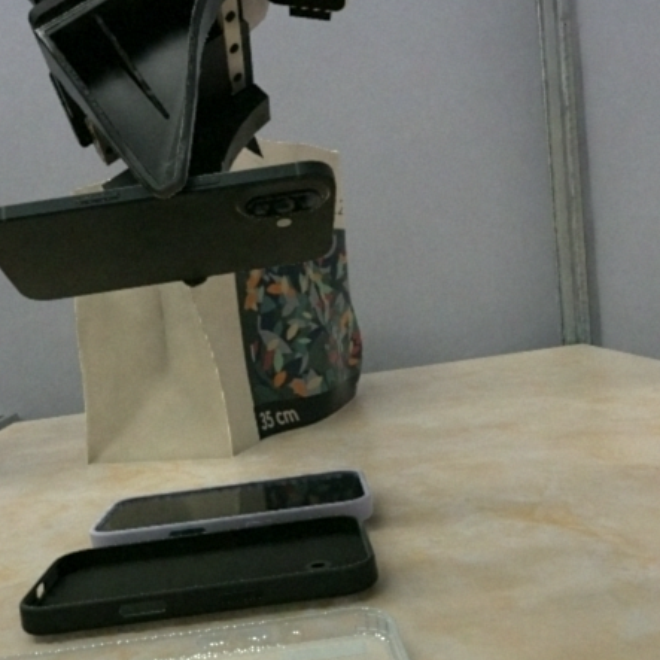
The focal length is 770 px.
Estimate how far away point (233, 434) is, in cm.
60.2
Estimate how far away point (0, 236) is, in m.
0.307
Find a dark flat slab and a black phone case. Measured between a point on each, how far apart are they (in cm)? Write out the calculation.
Dark flat slab: at (209, 237), depth ≈ 33.1 cm
Black phone case: at (338, 562), depth ≈ 34.1 cm
Offset in the image plane ≈ 15.3 cm
Depth offset = 34.1 - 33.1 = 1.0 cm
Straight-line distance = sqrt(offset in the image plane^2 + depth offset^2) = sqrt(15.3^2 + 1.0^2) = 15.3 cm
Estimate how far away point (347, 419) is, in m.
0.675
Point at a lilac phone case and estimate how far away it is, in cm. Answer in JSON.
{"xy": [356, 508], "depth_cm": 39.1}
